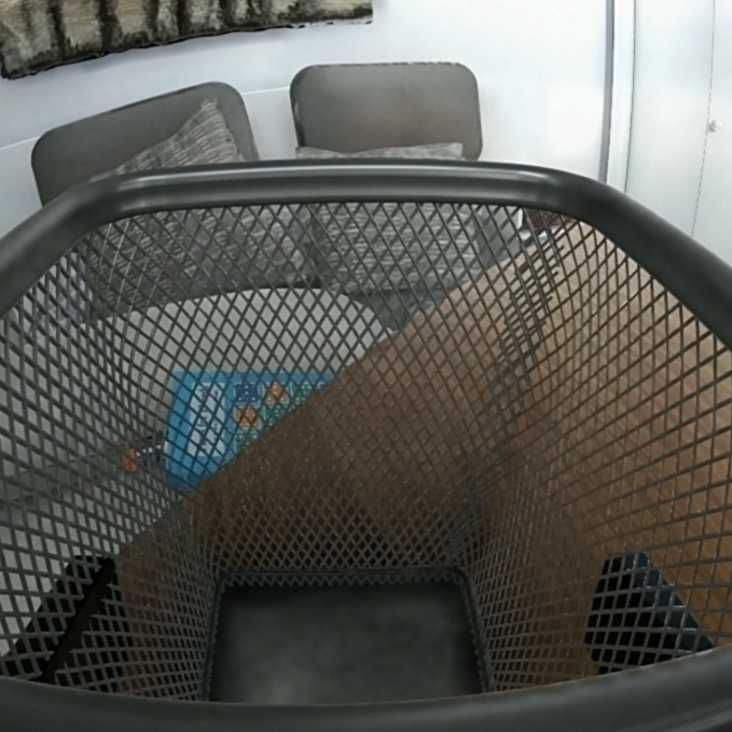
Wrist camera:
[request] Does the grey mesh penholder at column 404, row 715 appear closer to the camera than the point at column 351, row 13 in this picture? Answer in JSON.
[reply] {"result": true}
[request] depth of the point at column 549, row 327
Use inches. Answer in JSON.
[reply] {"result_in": 10.9}
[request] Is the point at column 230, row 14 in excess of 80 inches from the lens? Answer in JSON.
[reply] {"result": false}
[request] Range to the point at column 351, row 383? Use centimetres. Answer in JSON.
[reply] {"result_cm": 22.9}
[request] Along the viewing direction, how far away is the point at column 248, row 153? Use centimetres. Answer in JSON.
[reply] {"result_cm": 146.9}
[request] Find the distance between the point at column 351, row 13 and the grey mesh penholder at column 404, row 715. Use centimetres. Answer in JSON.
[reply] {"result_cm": 197.6}
